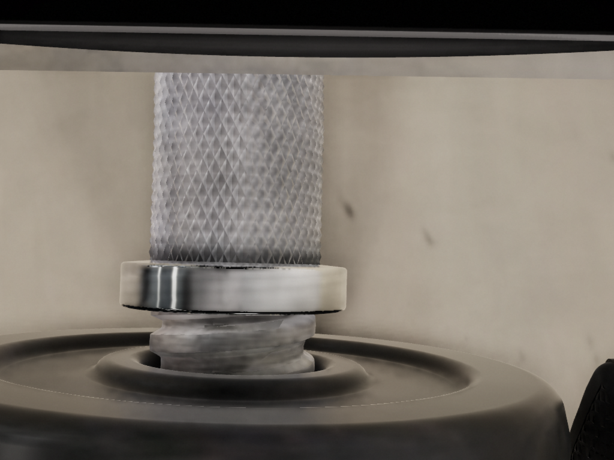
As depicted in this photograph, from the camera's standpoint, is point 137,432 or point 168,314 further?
point 168,314

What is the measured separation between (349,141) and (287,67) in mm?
137

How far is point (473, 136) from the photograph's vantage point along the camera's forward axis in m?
0.155

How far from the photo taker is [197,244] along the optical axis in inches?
3.78

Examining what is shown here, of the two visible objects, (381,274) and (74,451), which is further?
(381,274)

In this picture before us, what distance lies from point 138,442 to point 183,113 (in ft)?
0.166

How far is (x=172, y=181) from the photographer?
3.89 inches

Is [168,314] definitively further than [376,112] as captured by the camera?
No

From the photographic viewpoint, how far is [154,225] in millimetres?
103

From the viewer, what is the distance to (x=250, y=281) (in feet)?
0.299

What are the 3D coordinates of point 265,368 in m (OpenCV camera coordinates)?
(-0.006, 0.019, 0.098)

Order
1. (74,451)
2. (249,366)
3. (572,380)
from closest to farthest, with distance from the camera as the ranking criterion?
1. (74,451)
2. (249,366)
3. (572,380)

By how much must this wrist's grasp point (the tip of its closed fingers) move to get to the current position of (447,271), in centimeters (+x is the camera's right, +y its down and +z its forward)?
(3.9, -1.7, 4.9)

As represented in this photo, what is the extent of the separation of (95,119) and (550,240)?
0.332 feet

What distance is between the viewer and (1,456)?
6.3cm

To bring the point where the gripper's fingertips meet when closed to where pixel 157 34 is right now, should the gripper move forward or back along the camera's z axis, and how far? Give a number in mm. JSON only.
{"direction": "back", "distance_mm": 84}

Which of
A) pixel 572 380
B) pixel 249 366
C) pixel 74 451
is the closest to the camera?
pixel 74 451

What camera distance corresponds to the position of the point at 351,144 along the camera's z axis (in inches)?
6.10

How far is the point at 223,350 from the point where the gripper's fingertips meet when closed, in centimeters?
1.4

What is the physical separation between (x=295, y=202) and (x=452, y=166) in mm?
65

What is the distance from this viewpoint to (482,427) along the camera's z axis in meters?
0.071

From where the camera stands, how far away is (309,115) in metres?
0.102

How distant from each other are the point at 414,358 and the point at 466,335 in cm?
3.4

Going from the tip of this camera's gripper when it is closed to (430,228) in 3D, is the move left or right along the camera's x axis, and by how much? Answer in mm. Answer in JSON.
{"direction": "right", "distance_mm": 35}

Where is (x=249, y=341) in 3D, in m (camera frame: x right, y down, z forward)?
(-0.008, 0.015, 0.095)

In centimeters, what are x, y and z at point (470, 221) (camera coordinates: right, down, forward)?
(3.5, -0.2, 15.4)

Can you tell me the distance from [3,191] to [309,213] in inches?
3.32
